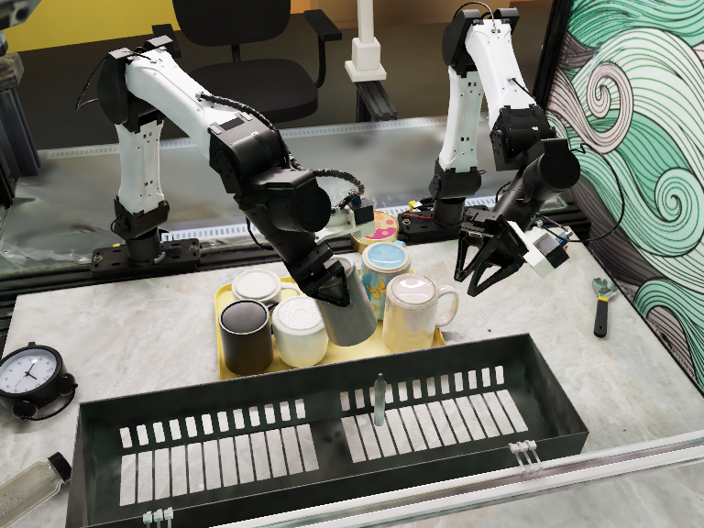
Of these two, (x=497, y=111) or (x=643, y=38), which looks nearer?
(x=497, y=111)

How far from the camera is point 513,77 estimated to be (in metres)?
0.952

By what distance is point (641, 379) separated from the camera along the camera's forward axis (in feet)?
3.416

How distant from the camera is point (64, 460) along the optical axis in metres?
0.859

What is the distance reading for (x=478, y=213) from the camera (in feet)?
2.899

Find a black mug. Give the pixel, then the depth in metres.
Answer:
(254, 351), 0.989 metres

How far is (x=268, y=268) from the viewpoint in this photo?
122.8cm

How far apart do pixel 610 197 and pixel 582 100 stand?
0.225 meters

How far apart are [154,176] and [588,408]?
31.25 inches

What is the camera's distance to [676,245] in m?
1.118

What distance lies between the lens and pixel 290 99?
93.54 inches

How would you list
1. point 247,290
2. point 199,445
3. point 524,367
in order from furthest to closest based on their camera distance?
point 247,290 → point 199,445 → point 524,367

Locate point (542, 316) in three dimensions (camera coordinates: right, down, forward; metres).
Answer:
(0.344, 0.095, 1.146)

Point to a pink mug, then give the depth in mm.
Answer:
(406, 323), 1012 mm

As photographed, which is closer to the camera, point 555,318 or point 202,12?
point 555,318

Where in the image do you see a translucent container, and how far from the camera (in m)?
[15,506], 0.812 m

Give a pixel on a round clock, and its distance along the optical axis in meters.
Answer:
[26, 394], 0.940 meters

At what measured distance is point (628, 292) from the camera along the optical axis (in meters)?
1.267

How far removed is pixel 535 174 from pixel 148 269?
0.733 metres

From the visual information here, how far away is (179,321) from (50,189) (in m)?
0.537

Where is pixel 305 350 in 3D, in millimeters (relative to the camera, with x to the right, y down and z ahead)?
(-73, 137, 1004)
